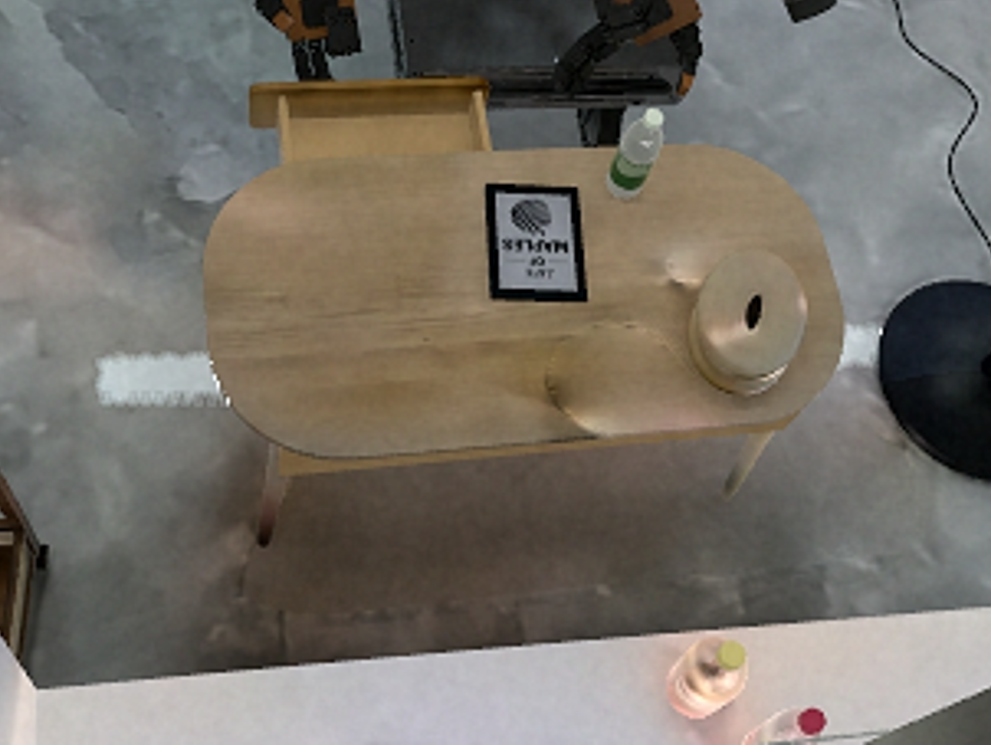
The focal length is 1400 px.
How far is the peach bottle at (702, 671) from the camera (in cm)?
182.4
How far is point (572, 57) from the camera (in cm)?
226.7
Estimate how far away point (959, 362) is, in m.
2.755
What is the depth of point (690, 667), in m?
1.881
